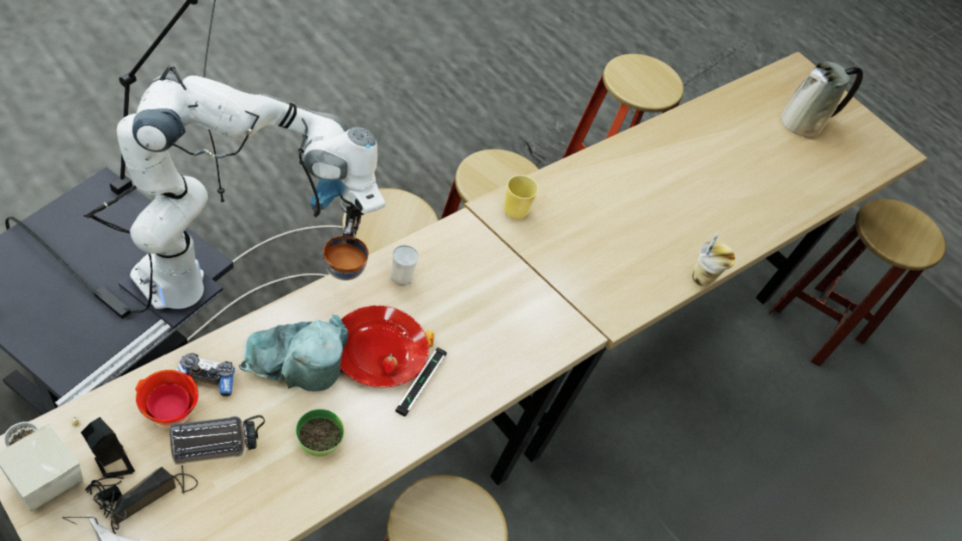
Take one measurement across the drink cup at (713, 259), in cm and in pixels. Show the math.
Real size ≈ 14.4 cm
Edges: (692, 281), (727, 246)
Apparent size = √((727 − 692)² + (281 − 246)²) = 49 px
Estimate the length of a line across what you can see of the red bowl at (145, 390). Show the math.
Real size ≈ 14.6 cm
Edges: (138, 408), (197, 387)
Apparent size = √((197 − 138)² + (408 − 387)²) = 63 px
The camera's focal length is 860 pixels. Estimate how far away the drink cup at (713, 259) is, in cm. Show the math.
Depth = focal length × real size ÷ apparent size = 860 × 14.4 ÷ 49 = 252.7 cm
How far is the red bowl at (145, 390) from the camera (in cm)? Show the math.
Depth = focal length × real size ÷ apparent size = 860 × 14.6 ÷ 63 = 199.3 cm
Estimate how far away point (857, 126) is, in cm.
309.4
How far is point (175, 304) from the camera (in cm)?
252.4
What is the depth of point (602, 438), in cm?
337.2
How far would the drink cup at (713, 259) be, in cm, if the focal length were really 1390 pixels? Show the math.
Depth = focal length × real size ÷ apparent size = 1390 × 14.4 ÷ 49 = 408.5 cm
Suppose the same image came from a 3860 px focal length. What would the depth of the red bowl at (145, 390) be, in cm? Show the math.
Depth = focal length × real size ÷ apparent size = 3860 × 14.6 ÷ 63 = 894.5 cm
